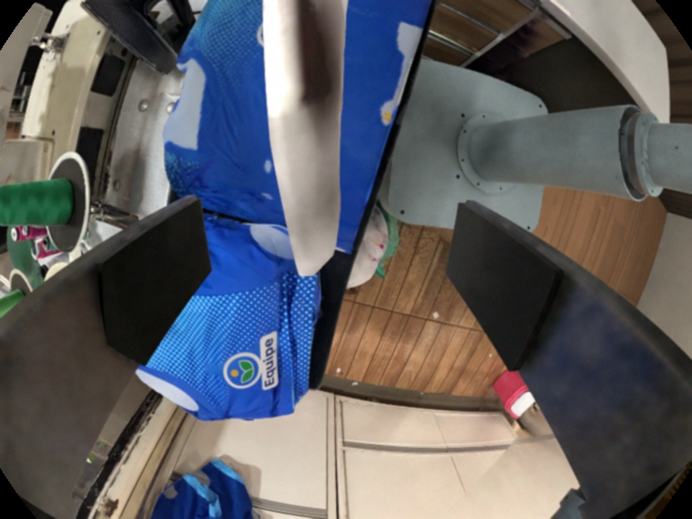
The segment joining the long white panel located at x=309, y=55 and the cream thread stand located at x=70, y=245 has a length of 31.7 centimeters.
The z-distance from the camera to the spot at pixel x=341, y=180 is 33.3 centimeters.
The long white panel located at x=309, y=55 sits 8.8 centimeters from the camera.
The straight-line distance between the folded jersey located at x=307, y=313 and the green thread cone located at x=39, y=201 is 33.7 centimeters.
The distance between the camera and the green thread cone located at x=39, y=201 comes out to 14.6 centimeters.
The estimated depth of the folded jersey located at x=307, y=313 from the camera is 33.5 centimeters.
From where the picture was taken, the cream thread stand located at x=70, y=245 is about 20.0 centimeters away.
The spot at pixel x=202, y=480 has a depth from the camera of 60.6 centimeters.
